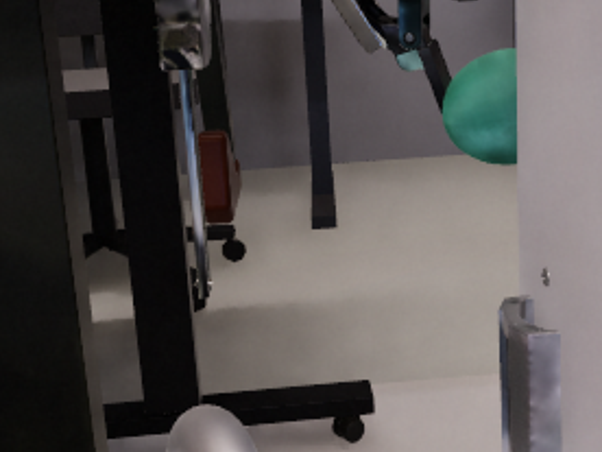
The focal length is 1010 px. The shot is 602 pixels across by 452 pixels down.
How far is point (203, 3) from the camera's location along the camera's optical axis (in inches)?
21.98

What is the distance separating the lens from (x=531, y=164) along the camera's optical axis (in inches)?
16.81

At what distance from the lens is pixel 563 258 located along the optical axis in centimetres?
38.7

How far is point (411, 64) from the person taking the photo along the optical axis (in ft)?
1.69

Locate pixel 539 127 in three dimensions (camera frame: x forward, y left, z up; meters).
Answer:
(0.409, -0.098, 0.040)

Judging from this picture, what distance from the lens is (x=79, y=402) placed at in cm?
69.8

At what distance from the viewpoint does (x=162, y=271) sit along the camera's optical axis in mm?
1477

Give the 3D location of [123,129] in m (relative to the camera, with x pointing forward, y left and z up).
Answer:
(1.424, 0.242, 0.132)

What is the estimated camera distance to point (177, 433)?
293mm

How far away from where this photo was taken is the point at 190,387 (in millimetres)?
1524

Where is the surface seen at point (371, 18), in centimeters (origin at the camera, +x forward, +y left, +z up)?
(50.9, -3.6, 10.5)

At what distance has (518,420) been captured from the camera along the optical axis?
0.41 metres
